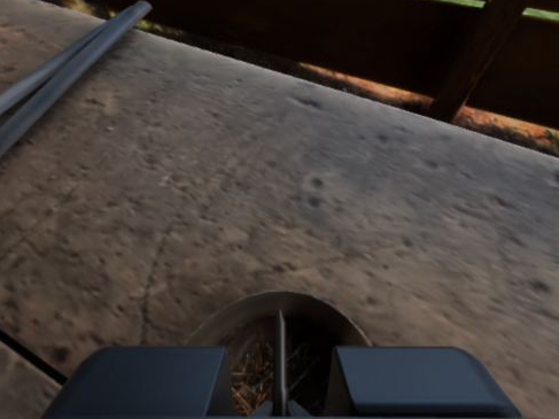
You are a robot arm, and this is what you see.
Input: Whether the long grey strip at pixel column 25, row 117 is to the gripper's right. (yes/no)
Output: no
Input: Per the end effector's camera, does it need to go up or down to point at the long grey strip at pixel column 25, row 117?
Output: up
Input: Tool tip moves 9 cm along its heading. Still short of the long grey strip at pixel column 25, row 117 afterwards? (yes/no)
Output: yes
